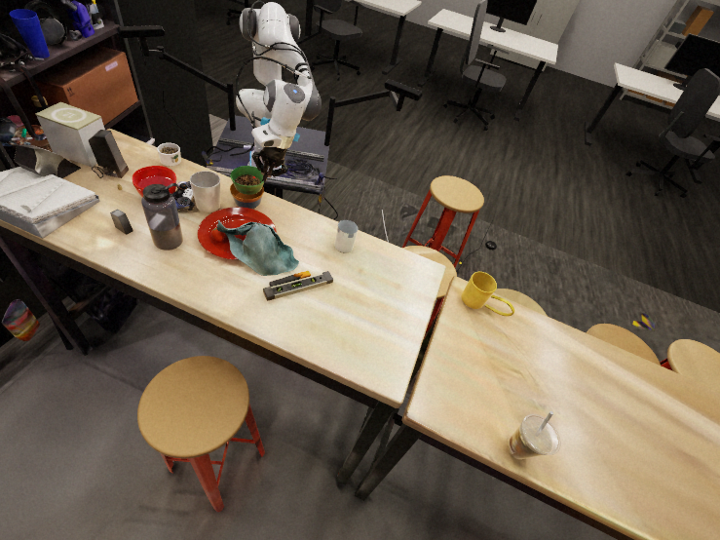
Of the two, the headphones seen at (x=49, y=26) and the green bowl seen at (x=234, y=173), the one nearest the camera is the green bowl.
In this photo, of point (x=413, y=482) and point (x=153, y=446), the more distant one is point (x=413, y=482).
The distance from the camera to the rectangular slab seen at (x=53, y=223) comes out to 3.9 feet.
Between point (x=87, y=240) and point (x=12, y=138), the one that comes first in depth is point (x=87, y=240).
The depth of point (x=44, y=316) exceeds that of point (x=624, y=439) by 3.1 feet.
